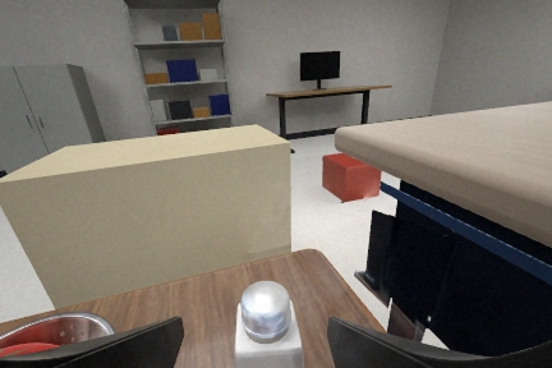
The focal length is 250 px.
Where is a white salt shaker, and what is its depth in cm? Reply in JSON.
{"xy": [274, 312], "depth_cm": 10.8}
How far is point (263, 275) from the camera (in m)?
0.231
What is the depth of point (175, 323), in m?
0.104
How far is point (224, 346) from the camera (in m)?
0.171
